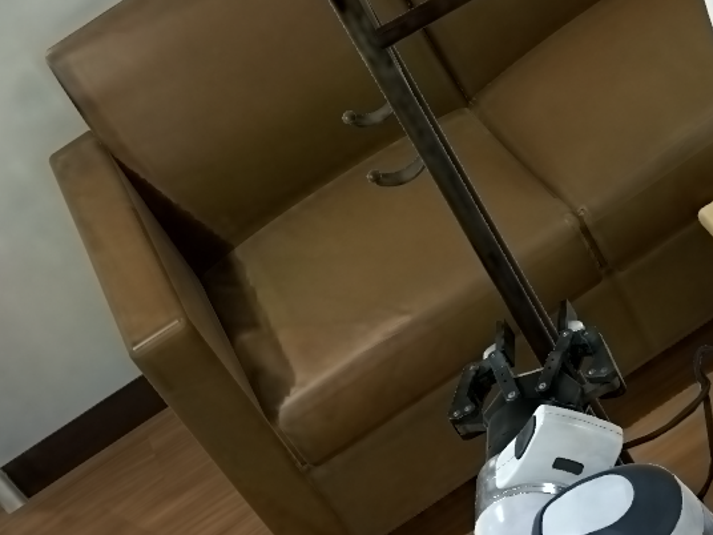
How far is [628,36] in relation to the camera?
3.044 m

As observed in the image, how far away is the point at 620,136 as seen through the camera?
284.8 cm

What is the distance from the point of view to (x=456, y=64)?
318.3cm

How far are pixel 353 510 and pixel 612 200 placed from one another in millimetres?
660

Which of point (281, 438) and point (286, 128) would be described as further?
point (286, 128)

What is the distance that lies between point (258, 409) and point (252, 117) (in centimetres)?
60.0

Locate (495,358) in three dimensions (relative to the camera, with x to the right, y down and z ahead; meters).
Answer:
(0.110, 0.072, 1.405)

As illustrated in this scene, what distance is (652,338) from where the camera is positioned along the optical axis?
9.647 feet

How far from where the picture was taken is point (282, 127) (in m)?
3.148

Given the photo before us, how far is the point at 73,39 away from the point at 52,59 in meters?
0.050

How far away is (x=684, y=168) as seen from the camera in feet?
9.107

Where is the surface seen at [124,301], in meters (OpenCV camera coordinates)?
(-0.353, 0.052, 2.724)

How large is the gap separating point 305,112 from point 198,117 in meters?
0.188

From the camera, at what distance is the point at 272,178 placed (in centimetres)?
317.4

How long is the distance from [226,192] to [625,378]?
777mm

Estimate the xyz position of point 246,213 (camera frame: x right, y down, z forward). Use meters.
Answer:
(-0.196, -0.096, 3.186)

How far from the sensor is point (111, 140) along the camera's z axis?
310.5 centimetres

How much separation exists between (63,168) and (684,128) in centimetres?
107.5

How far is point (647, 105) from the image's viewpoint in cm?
286.6
